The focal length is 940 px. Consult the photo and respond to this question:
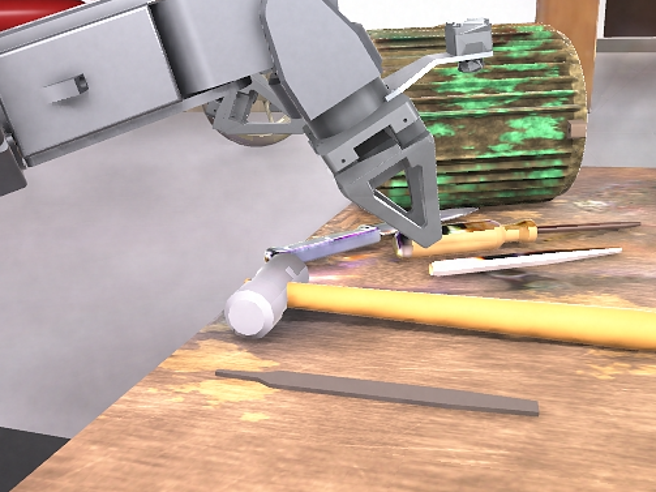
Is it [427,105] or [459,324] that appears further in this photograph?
[427,105]

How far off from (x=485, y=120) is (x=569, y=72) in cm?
9.6

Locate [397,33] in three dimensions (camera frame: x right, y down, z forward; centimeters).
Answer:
(6.7, -20.5, 91.3)

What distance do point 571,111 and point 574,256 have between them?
0.169m

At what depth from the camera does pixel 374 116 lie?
0.586m

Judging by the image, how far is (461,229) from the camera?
812mm

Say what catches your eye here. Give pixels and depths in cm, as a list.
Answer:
- pointed metal bar (484,266): 77.1 cm
- amber handled screwdriver (479,232): 81.4 cm
- dark flat metal file (498,402): 54.3 cm
- hammer (633,330): 60.5 cm

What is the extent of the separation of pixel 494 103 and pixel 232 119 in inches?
9.74

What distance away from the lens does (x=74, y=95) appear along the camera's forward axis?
53.8 centimetres

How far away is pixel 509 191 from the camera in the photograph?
3.071 ft

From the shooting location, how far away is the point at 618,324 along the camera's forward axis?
608mm

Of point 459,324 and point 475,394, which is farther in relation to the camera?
point 459,324

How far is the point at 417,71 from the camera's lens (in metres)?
0.607

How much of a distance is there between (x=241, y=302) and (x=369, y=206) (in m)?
0.108

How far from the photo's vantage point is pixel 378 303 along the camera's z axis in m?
0.650

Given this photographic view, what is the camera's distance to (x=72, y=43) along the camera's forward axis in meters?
0.541

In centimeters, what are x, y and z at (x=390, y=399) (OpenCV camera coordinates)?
(3.7, 9.0, 55.3)

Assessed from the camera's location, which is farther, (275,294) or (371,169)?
(275,294)
